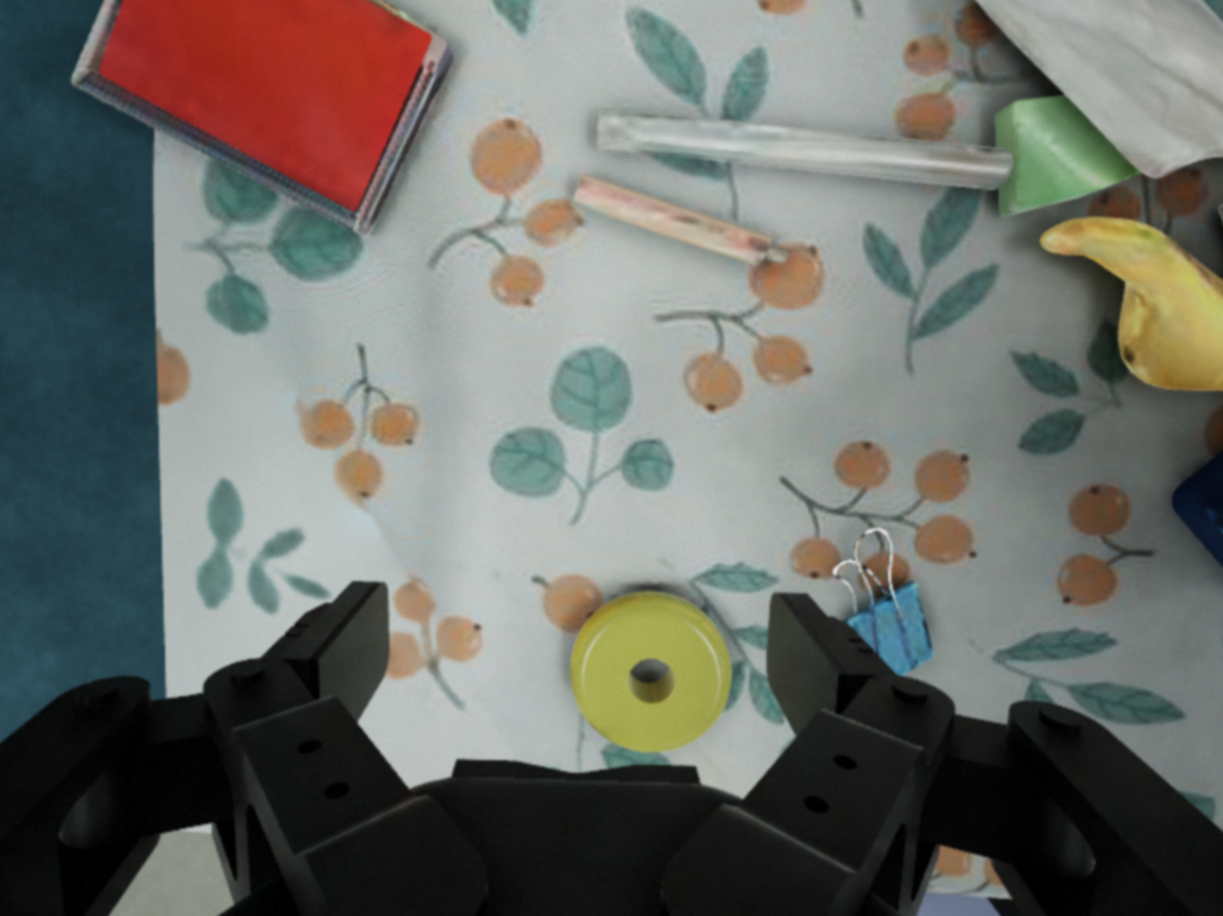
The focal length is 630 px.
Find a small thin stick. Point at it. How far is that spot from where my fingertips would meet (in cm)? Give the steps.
Where the fingertips would meet: pixel (578, 618), depth: about 14.8 cm
Small thin stick: pixel (739, 246), depth: about 24.0 cm
Forward = object depth - fingertip depth = 24.0 - 14.8 = 9.2 cm
Right of the fingertips: about 6.1 cm
Down from the fingertips: about -11.2 cm
Straight-line distance = sqrt(forward^2 + right^2 + down^2) = sqrt(9.2^2 + 6.1^2 + (-11.2)^2) = 15.7 cm
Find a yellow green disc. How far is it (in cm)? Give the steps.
Position in the image: (642, 627)
Opposite edges: (570, 672), (731, 672)
Apparent size = 731 - 570 = 161 px
Real size: about 6.4 cm
Distance from the camera = focal length * real size / apparent size = 630 * 6.4 / 161 = 25.0 cm
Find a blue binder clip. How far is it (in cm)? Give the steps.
Position in the image: (896, 620)
Opposite edges: (853, 555), (916, 666)
Apparent size = sqrt((916 - 853)^2 + (666 - 555)^2) = 128 px
Real size: about 4.8 cm
Distance from the camera = focal length * real size / apparent size = 630 * 4.8 / 128 = 23.6 cm
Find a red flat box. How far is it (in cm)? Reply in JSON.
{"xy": [318, 69], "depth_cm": 23.9}
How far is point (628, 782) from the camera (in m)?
0.077
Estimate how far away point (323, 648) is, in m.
0.108
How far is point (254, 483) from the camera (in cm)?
26.8
